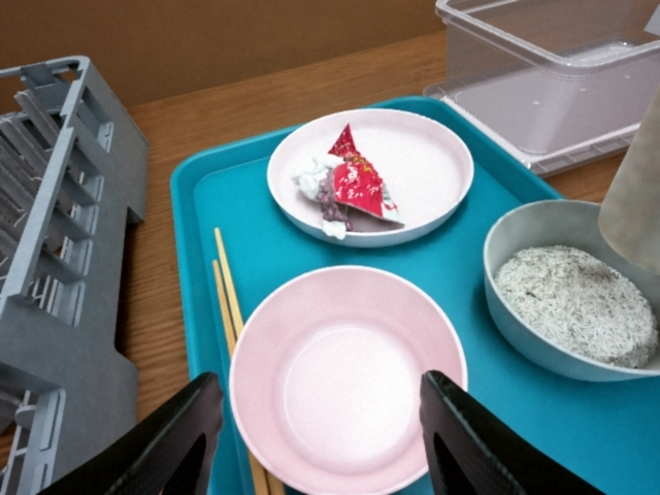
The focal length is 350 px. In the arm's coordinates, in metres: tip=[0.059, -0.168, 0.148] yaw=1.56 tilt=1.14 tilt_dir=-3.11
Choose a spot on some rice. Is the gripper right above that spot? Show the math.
Rice: pixel (585, 287)
Where the gripper would land: (344, 467)
Offset right in the picture ≈ 0.149 m
Offset up in the picture ≈ 0.086 m
Picture right, in the arm's axes = (cos(yaw), sin(yaw)) = (cos(1.56), sin(1.56)) = (0.011, 1.000)
Picture up, in the arm's axes = (-sin(yaw), cos(yaw)) = (-1.000, 0.011)
Move = offset right × picture right + offset up × picture up = 0.149 × (0.011, 1.000) + 0.086 × (-1.000, 0.011) = (-0.084, 0.150) m
New position = tip + move = (0.059, -0.168) + (-0.084, 0.150) = (-0.025, -0.018) m
Length of the move = √((-0.084)² + 0.150²) = 0.172 m
Lined up (within 0.02 m)? 0.172 ≥ 0.02, so no
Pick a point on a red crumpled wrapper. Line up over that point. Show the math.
Red crumpled wrapper: pixel (359, 172)
Where the gripper would land: (344, 467)
Offset right in the picture ≈ 0.021 m
Offset up in the picture ≈ 0.194 m
Picture right, in the arm's axes = (cos(yaw), sin(yaw)) = (cos(1.56), sin(1.56)) = (0.011, 1.000)
Picture up, in the arm's axes = (-sin(yaw), cos(yaw)) = (-1.000, 0.011)
Move = offset right × picture right + offset up × picture up = 0.021 × (0.011, 1.000) + 0.194 × (-1.000, 0.011) = (-0.194, 0.023) m
New position = tip + move = (0.059, -0.168) + (-0.194, 0.023) = (-0.135, -0.145) m
Length of the move = √((-0.194)² + 0.023²) = 0.195 m
Lined up already (within 0.02 m)? 0.195 ≥ 0.02, so no
